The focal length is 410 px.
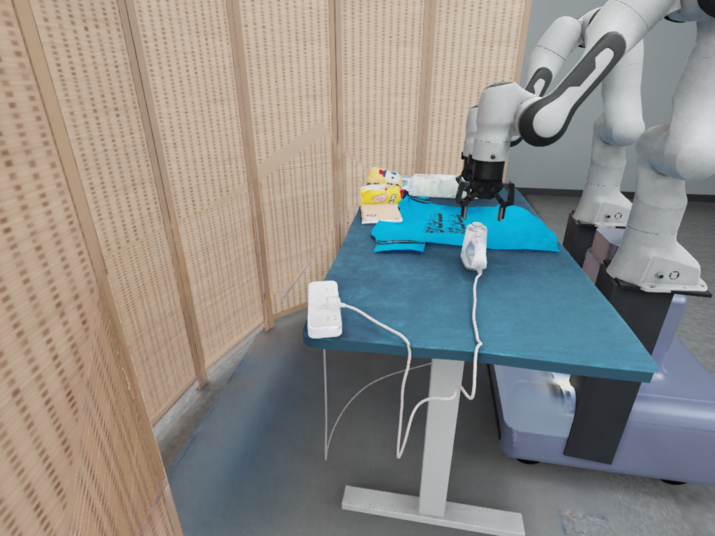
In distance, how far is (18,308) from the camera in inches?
22.87

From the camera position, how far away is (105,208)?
1.29 m

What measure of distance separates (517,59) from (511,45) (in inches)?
3.04

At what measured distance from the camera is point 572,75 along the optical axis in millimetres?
858

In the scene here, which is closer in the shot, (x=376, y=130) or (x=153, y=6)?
(x=153, y=6)

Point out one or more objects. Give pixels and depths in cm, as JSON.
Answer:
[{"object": "brown spiral notebook", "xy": [377, 212], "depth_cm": 160.5}, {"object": "white power strip", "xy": [327, 326], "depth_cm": 85.8}, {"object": "white steamer cord", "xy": [430, 398], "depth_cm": 88.8}, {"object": "yellow plush toy", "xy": [376, 177], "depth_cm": 186.5}]

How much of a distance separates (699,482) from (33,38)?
2.00 metres

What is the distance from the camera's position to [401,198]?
5.575 ft

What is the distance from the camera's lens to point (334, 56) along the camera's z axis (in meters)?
2.01

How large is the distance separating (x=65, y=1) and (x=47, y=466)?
45.70 inches

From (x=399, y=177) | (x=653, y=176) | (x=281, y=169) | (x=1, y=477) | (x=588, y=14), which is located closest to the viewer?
(x=1, y=477)

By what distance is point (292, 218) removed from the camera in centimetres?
217.5

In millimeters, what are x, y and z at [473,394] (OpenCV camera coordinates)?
(223, 243, 793)

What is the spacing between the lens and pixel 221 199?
1.81 m

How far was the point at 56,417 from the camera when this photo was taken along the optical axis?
648mm

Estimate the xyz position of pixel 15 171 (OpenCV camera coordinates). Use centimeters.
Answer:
(-47.9, -13.6, 57.8)

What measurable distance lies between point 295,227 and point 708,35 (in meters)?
1.74

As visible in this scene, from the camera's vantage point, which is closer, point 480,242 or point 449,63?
point 480,242
